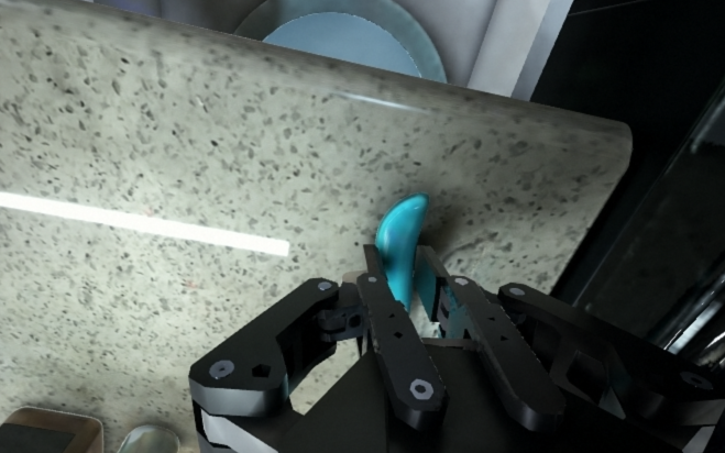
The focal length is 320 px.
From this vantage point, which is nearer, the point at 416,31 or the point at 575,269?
the point at 575,269

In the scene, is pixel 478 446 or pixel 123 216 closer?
pixel 478 446

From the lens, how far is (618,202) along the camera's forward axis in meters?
0.169

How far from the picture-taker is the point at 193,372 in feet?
0.245

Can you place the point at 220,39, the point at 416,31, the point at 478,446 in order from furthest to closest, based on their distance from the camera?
the point at 416,31
the point at 220,39
the point at 478,446

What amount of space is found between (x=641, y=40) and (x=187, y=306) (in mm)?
283

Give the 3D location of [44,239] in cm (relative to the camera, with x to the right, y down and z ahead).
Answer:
(-17.1, 0.7, 15.9)

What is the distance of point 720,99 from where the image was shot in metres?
0.135

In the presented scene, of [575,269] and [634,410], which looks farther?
[575,269]

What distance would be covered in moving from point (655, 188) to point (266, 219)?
18.0 centimetres

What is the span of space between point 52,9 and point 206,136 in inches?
2.88

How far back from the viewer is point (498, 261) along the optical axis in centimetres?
18.4

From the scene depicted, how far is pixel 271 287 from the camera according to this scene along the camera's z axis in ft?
0.600

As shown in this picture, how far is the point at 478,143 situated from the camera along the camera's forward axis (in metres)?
0.153

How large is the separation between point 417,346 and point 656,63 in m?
0.183

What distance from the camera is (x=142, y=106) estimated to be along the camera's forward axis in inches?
5.29

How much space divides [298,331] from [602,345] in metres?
0.089

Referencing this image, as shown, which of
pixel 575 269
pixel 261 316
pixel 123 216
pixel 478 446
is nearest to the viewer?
pixel 478 446

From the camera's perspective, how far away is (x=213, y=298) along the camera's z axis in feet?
0.603

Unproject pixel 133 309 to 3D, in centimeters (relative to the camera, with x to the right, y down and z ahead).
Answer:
(-13.9, 5.0, 18.4)

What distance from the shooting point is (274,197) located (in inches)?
6.22

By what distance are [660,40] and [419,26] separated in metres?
0.131

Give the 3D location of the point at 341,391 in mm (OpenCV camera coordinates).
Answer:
(-6, 40, 79)
